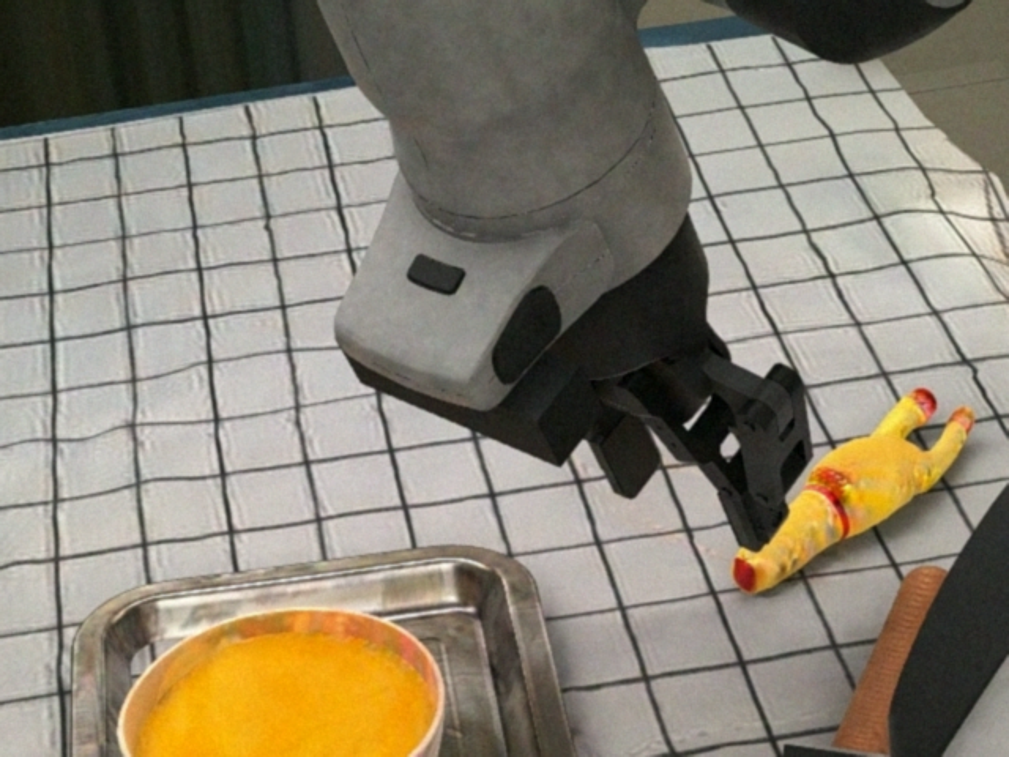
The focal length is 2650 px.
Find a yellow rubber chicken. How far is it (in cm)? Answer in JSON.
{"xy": [836, 488], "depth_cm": 109.0}
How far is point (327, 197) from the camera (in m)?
1.396
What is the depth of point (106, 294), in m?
1.324
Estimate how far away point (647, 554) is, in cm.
110.6
